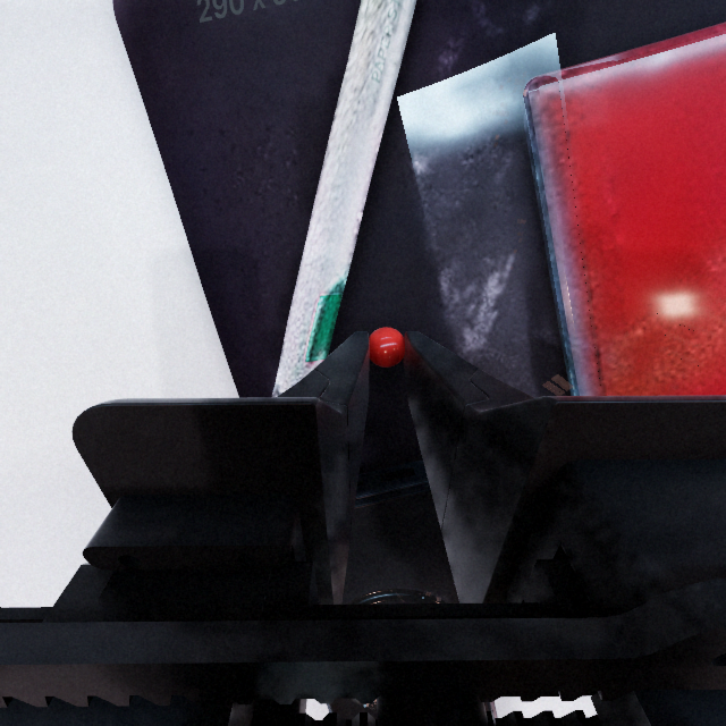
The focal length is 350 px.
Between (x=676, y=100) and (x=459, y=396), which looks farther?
(x=676, y=100)

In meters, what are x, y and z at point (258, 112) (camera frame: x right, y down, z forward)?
(-0.034, -0.081, 0.113)

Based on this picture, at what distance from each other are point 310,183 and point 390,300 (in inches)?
1.89

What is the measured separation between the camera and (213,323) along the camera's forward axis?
0.133 metres

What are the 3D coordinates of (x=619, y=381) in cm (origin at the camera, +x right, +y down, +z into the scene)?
(9.5, 0.7, 12.8)

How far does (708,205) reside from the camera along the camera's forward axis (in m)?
0.115

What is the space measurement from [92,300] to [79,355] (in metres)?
0.023

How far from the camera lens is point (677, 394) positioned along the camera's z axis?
0.129 meters

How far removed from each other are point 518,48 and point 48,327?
19.1 cm

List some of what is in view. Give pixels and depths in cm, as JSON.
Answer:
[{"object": "red bead", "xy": [388, 355], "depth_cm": 10.6}, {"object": "thin white strip", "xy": [368, 66], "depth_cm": 10.0}]

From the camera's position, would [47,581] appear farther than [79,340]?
Yes

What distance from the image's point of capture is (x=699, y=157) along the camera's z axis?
0.112m

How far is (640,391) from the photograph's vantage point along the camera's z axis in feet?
0.423

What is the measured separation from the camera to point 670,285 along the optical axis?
12.1 cm

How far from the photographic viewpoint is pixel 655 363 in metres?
0.127

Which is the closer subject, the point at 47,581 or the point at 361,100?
the point at 361,100

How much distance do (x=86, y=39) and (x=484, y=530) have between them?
0.593 ft

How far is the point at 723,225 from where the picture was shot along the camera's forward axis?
11.7cm
